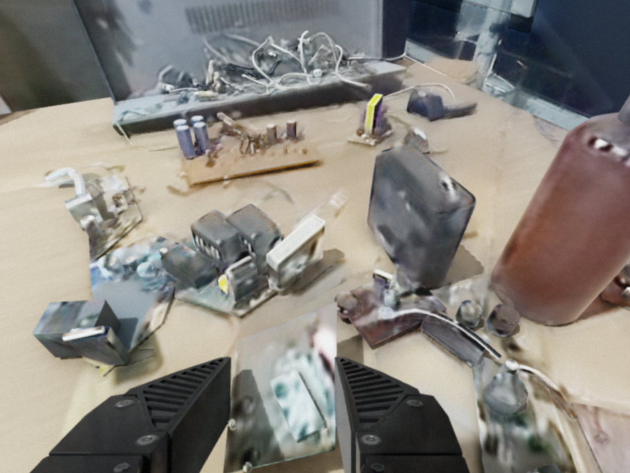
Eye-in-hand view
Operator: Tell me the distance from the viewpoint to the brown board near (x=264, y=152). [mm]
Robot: about 396 mm
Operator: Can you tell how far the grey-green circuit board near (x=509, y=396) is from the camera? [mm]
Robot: about 183 mm
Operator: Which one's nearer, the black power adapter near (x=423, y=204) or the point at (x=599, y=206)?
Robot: the point at (x=599, y=206)
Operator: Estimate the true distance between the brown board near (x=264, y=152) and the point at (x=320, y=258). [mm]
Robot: about 178 mm
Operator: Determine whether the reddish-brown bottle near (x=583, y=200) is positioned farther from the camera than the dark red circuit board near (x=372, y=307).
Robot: no
